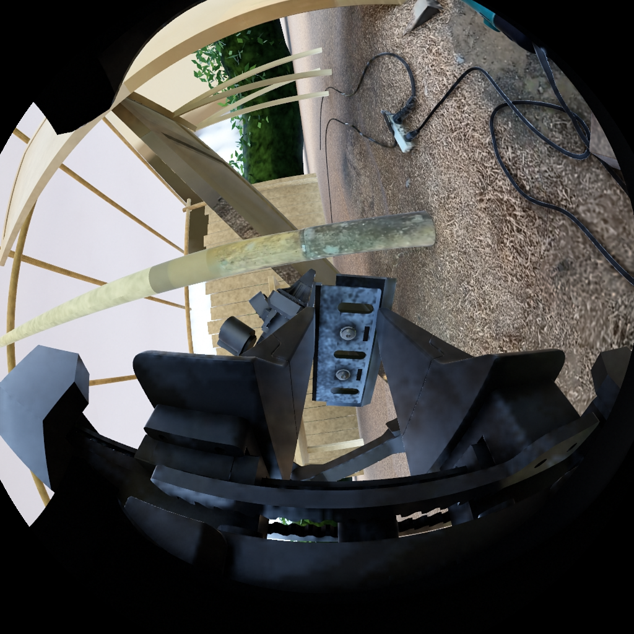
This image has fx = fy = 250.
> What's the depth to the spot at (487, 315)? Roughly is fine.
0.38 m
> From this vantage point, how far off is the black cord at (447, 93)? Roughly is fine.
0.24 m
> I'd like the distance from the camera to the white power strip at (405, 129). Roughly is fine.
0.41 m
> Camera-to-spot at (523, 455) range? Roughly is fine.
0.03 m
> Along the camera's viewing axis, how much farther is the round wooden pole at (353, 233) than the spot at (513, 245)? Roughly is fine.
0.22 m
